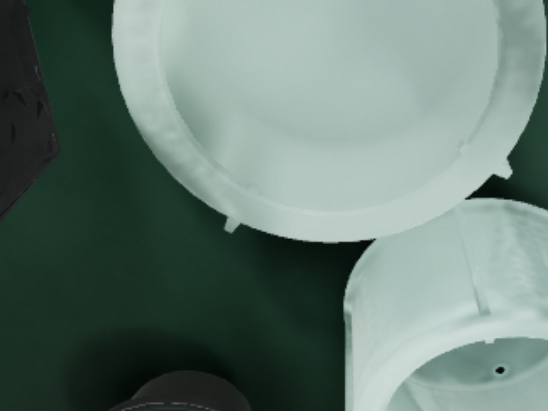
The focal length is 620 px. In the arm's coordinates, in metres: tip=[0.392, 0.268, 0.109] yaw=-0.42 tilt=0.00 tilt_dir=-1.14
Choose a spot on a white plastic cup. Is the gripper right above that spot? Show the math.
White plastic cup: at (330, 53)
Where the gripper would land: (339, 8)
Gap right in the picture ≈ -0.002 m
Gap up in the picture ≈ -0.008 m
Picture right, in the arm's axes = (cos(yaw), sin(yaw)) = (cos(-0.42), sin(-0.42)) = (0.913, -0.408)
Picture up, in the arm's axes = (-sin(yaw), cos(yaw)) = (0.408, 0.913)
Move = gap right · picture right + gap up · picture up = -0.002 · (0.913, -0.408) + (-0.008) · (0.408, 0.913) = (-0.005, -0.006) m
New position = tip + move = (0.392, 0.268) + (-0.005, -0.006) = (0.387, 0.262) m
Length of the move = √((-0.005)² + (-0.006)²) = 0.008 m
Lined up (within 0.02 m)? 0.008 < 0.02, so yes
